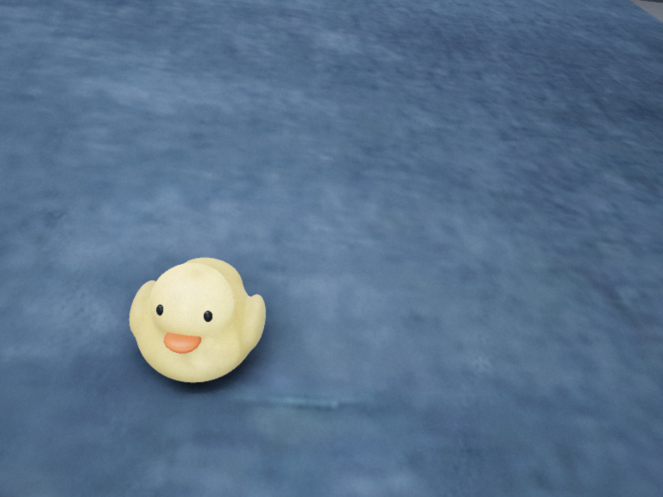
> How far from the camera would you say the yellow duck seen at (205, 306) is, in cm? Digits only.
13.5
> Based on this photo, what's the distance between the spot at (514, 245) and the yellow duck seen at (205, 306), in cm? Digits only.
14.1
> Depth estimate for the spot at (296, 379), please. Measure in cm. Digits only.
16.1
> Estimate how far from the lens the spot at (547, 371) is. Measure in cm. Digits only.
17.6
